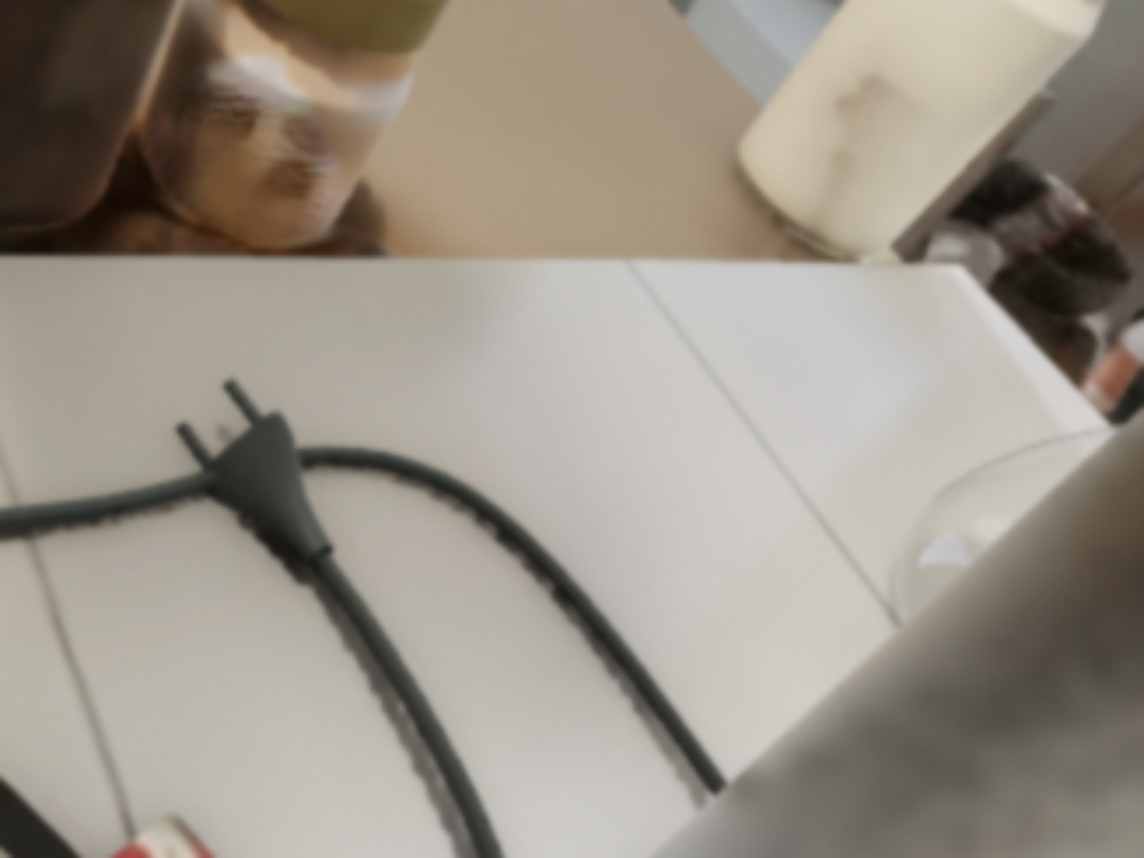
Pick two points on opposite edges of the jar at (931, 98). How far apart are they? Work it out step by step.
Real span ≈ 10.4 cm
Edge pixels: (829, 21), (989, 142)
Span in the image = sqrt((989 - 829)^2 + (142 - 21)^2) = 201 px
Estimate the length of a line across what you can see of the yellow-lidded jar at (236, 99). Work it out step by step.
Real span ≈ 7.9 cm
Edge pixels: (164, 61), (366, 167)
Span in the image = sqrt((366 - 164)^2 + (167 - 61)^2) = 228 px
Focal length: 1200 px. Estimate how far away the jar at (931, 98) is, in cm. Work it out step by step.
Distance from the camera = focal length * real span / span in the image = 1200 * 10.4 / 201 = 62.1 cm
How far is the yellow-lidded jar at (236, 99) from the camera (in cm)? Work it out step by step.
Distance from the camera = focal length * real span / span in the image = 1200 * 7.9 / 228 = 41.6 cm
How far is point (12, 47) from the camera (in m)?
0.33
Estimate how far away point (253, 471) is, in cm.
33.6
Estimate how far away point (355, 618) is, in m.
0.32
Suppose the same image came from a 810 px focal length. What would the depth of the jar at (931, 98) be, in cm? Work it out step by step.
Distance from the camera = focal length * real span / span in the image = 810 * 10.4 / 201 = 41.9 cm
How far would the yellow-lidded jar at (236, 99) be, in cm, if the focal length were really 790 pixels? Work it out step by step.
Distance from the camera = focal length * real span / span in the image = 790 * 7.9 / 228 = 27.4 cm
